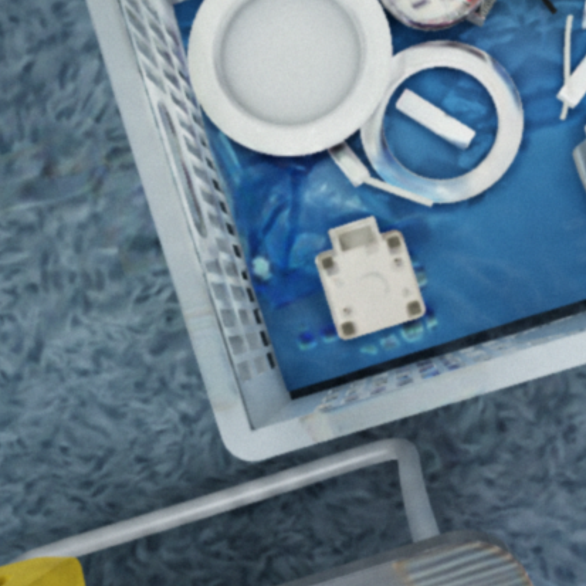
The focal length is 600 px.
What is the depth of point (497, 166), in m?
0.446
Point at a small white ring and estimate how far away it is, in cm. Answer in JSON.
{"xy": [501, 97], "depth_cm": 44.7}
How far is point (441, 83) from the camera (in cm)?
46.3
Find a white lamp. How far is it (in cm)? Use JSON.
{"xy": [300, 63], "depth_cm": 44.3}
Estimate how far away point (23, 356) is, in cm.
46.9
